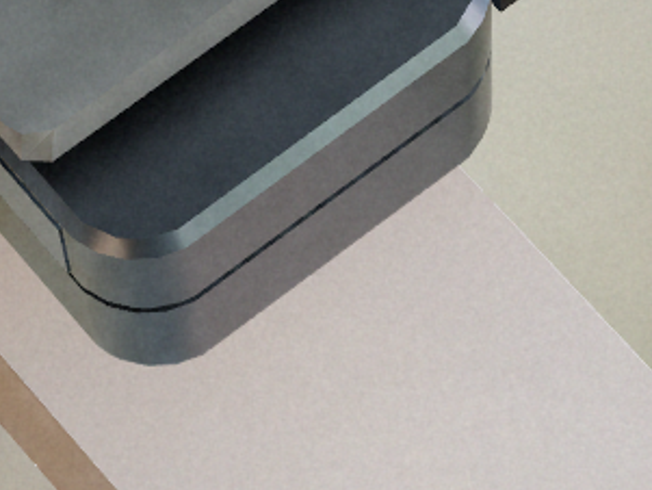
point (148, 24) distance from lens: 34.0 centimetres.
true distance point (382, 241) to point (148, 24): 10.7 centimetres.
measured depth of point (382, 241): 44.3 centimetres.
